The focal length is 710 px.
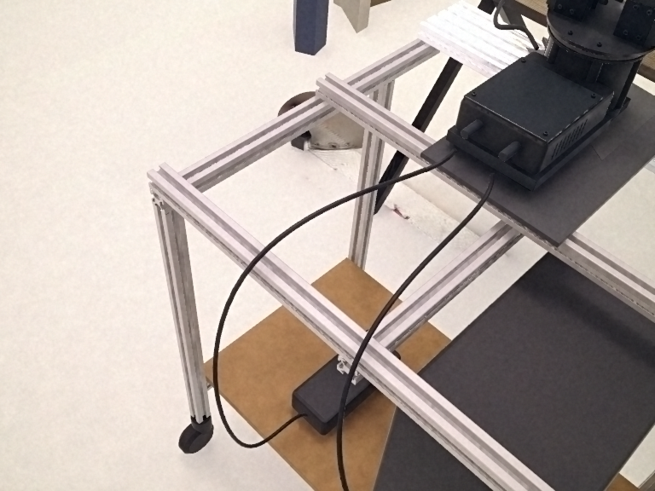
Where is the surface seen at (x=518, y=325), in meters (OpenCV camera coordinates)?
(0.164, 0.068, 0.606)

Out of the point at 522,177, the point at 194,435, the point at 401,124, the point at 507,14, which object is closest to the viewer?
the point at 522,177

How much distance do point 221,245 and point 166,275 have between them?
0.538 ft

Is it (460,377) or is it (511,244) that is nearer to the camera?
(460,377)

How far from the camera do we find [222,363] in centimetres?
90.8

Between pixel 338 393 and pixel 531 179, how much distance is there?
37.4cm

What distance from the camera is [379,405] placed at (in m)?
0.88

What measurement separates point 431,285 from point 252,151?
0.740 feet

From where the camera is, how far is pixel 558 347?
59.3 cm

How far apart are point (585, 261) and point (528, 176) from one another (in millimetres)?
86

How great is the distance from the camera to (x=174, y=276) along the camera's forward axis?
71.5 cm

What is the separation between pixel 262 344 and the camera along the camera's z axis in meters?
0.93

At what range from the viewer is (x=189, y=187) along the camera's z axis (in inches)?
24.16

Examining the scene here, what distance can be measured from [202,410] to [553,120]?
1.972 feet

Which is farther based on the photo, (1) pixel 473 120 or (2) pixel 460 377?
(1) pixel 473 120

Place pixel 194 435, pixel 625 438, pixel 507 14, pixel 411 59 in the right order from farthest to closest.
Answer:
pixel 507 14
pixel 194 435
pixel 411 59
pixel 625 438

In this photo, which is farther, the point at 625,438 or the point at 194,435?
the point at 194,435

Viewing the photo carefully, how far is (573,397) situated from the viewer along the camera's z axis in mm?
562

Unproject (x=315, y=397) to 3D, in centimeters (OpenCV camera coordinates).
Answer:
(-1.4, 18.2, 84.3)

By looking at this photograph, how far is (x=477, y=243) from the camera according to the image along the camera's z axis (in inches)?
24.36

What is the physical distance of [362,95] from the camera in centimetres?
71.4

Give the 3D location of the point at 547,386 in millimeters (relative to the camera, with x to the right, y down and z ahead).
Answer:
(177, 114, 568)

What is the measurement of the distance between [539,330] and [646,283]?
0.09 metres
